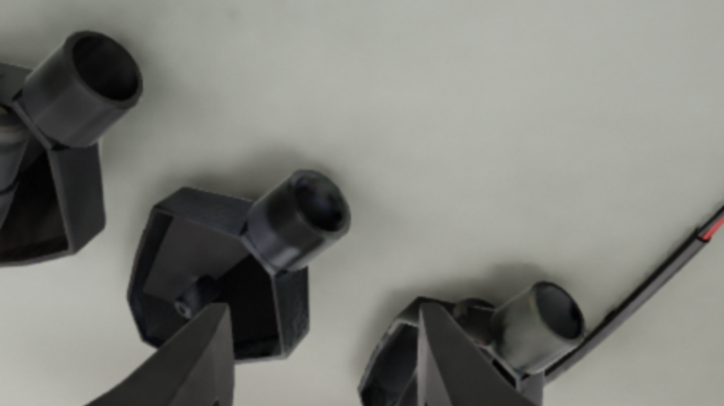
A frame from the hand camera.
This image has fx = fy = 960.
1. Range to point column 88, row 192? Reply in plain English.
About 195 millimetres.
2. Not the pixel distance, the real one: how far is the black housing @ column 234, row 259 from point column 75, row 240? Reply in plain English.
roughly 57 millimetres
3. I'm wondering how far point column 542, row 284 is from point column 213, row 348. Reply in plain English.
I get 120 millimetres.
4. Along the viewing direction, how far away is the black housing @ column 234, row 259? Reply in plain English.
I'd estimate 248 millimetres.
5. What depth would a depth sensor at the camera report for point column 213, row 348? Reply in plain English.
Approximately 126 millimetres.
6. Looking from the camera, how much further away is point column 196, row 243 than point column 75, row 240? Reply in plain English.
47 millimetres behind.
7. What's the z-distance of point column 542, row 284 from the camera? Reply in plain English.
About 228 millimetres.
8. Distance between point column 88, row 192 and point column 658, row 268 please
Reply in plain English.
About 129 millimetres apart.
